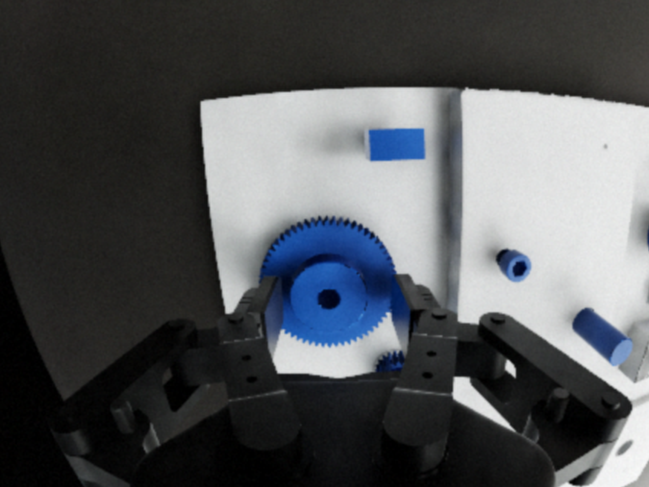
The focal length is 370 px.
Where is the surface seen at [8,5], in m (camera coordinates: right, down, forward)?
(-0.195, -0.139, 0.133)

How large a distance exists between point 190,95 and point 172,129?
0.02m

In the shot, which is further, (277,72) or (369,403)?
(277,72)

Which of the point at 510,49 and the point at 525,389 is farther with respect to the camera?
the point at 510,49

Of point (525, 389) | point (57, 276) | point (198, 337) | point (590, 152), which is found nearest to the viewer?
point (525, 389)

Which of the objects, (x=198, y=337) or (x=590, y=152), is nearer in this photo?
(x=198, y=337)

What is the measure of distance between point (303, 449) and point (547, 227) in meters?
0.15

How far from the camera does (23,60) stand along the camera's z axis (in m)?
0.14

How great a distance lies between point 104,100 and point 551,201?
0.731 feet

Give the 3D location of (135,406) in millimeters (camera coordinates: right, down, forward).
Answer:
(-48, 42, 80)

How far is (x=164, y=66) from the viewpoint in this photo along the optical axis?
0.494ft

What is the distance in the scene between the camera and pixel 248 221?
0.17 metres

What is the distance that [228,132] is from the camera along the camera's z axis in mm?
154

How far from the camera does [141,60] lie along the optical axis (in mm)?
149

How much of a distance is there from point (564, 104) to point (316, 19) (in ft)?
0.40

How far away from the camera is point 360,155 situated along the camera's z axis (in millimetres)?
157

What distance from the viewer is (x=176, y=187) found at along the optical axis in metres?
0.17

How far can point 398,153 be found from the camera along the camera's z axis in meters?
0.13

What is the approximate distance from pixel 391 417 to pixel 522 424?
5.3 centimetres

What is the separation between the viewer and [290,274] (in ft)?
0.53

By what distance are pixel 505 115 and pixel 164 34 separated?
0.16m

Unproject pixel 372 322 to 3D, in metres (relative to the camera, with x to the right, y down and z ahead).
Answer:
(0.022, 0.037, 0.170)

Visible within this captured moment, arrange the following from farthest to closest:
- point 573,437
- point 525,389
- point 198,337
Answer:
point 198,337, point 525,389, point 573,437
